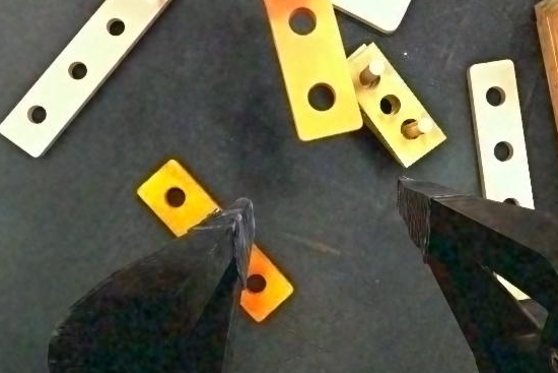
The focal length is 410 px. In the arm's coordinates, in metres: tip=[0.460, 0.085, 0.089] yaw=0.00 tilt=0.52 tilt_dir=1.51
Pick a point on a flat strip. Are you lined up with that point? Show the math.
Flat strip: pixel (329, 62)
Where the gripper would land: (304, 184)
Error right in the image ~ 0.013 m
Error up in the image ~ 0.057 m
Image right, in the arm's axes = (cos(yaw), sin(yaw)) = (cos(0.00), sin(0.00)) = (1.000, 0.000)
Image up, in the arm's axes = (-sin(yaw), cos(yaw)) = (0.000, 1.000)
Move = error right * image right + error up * image up = 0.013 * (1.000, 0.000) + 0.057 * (0.000, 1.000) = (0.013, 0.057) m
Goal = tip + move = (0.460, 0.085) + (0.013, 0.057) = (0.473, 0.142) m
Length of the move = sqrt(0.013**2 + 0.057**2) = 0.058 m
Lined up (within 0.02 m)? 0.058 >= 0.02, so no
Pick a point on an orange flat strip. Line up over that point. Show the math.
Orange flat strip: pixel (201, 201)
Where the gripper would land: (304, 184)
Error right in the image ~ -0.064 m
Error up in the image ~ -0.004 m
Image right, in the arm's axes = (cos(yaw), sin(yaw)) = (cos(0.00), sin(0.00)) = (1.000, 0.000)
Image up, in the arm's axes = (-sin(yaw), cos(yaw)) = (0.000, 1.000)
Move = error right * image right + error up * image up = -0.064 * (1.000, 0.000) + (-0.004) * (0.000, 1.000) = (-0.064, -0.004) m
Goal = tip + move = (0.460, 0.085) + (-0.064, -0.004) = (0.396, 0.081) m
Length of the move = sqrt((-0.064)**2 + (-0.004)**2) = 0.064 m
Lined up to begin with (within 0.02 m)? 0.064 >= 0.02, so no
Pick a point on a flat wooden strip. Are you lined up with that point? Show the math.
Flat wooden strip: pixel (495, 188)
Where the gripper would land: (304, 184)
Error right in the image ~ 0.119 m
Error up in the image ~ -0.015 m
Image right, in the arm's axes = (cos(yaw), sin(yaw)) = (cos(0.00), sin(0.00)) = (1.000, 0.000)
Image up, in the arm's axes = (-sin(yaw), cos(yaw)) = (0.000, 1.000)
Move = error right * image right + error up * image up = 0.119 * (1.000, 0.000) + (-0.015) * (0.000, 1.000) = (0.119, -0.015) m
Goal = tip + move = (0.460, 0.085) + (0.119, -0.015) = (0.579, 0.070) m
Length of the move = sqrt(0.119**2 + (-0.015)**2) = 0.120 m
Lined up (within 0.02 m)? 0.120 >= 0.02, so no
